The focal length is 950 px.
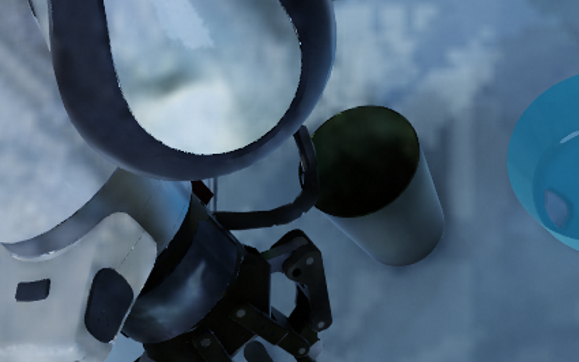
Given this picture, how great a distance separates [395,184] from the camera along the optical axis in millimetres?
648

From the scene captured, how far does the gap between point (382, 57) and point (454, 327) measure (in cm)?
22.8

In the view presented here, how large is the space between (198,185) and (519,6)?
31.7 centimetres

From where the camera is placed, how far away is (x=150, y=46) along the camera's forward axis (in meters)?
0.308

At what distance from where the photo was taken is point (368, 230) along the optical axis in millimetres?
566

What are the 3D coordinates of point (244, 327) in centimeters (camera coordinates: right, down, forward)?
(-2.5, 8.2, 53.1)

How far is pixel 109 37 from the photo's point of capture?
0.308 meters

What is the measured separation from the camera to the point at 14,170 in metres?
0.404

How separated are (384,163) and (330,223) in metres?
0.067

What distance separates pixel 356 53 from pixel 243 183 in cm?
13.3

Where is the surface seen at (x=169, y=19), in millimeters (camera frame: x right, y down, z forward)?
(-37, -51, 306)

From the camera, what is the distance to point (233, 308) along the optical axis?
0.515 m

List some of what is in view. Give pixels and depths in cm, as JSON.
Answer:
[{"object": "cup", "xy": [391, 188], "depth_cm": 65.1}]

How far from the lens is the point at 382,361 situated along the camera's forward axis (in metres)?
0.605

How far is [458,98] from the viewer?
0.677 metres
